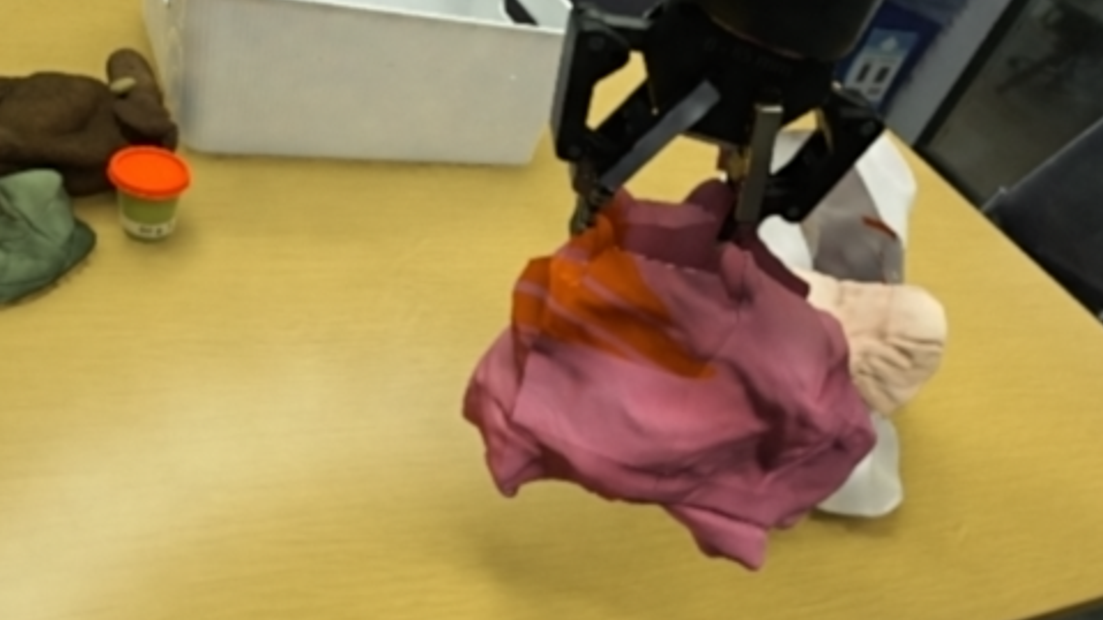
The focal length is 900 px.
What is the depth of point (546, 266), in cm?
42.2
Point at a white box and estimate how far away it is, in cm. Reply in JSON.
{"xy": [404, 42], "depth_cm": 79.3}
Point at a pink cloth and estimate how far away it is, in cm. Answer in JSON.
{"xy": [740, 383], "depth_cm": 41.2}
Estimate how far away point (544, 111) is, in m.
0.92
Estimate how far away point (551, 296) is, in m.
0.41
